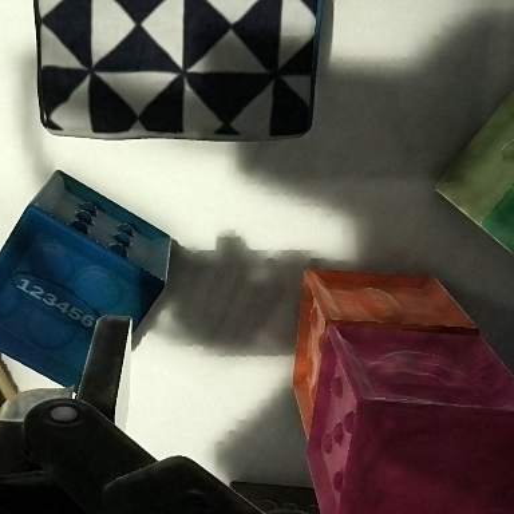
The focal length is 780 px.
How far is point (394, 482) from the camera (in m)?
0.23
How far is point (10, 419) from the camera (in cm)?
12.4
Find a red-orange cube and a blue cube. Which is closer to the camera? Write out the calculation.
Red-orange cube: pixel (384, 291), depth ≈ 30.7 cm
Blue cube: pixel (62, 276), depth ≈ 26.8 cm
Comparison: 26.8 < 30.7
Answer: blue cube
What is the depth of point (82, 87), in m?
0.22
